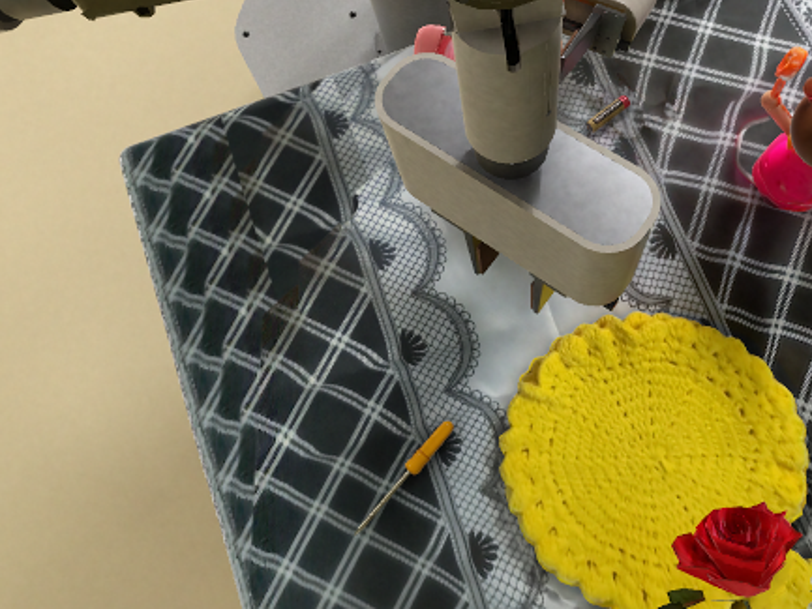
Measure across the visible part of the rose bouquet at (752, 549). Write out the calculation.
True size ≈ 6.9 cm
Endpoints: (699, 523), (783, 565)
Size in pixels = √((783 − 699)² + (565 − 523)²) = 94 px
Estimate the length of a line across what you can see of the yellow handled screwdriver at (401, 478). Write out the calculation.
True size ≈ 14.0 cm
Endpoints: (354, 535), (451, 421)
Size in pixels = √((451 − 354)² + (535 − 421)²) = 150 px
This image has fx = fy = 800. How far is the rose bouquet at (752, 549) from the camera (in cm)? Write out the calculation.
Depth = focal length × true size ÷ size in pixels = 800 × 6.9 ÷ 94 = 58.7 cm
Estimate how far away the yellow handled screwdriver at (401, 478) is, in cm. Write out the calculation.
Depth = focal length × true size ÷ size in pixels = 800 × 14.0 ÷ 150 = 74.7 cm
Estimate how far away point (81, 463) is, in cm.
157.3
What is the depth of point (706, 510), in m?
0.734
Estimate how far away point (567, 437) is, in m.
0.761
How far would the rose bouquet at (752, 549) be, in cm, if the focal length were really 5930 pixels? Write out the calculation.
Depth = focal length × true size ÷ size in pixels = 5930 × 6.9 ÷ 94 = 435.3 cm
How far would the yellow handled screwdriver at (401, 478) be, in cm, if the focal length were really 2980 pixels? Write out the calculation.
Depth = focal length × true size ÷ size in pixels = 2980 × 14.0 ÷ 150 = 278.1 cm
